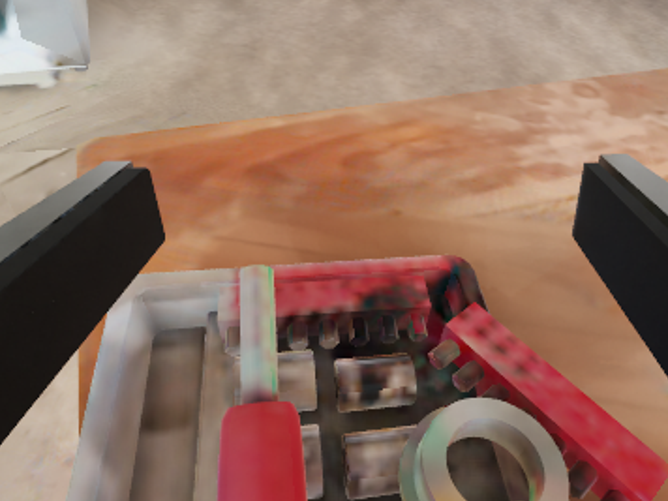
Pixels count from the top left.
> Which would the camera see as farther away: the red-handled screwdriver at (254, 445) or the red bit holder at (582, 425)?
the red bit holder
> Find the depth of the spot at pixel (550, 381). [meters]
0.135 meters
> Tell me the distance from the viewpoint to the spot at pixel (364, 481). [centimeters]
12.9 centimeters
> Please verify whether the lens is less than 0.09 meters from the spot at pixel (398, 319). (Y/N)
N
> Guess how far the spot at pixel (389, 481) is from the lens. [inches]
5.1 inches
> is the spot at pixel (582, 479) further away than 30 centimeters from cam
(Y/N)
N
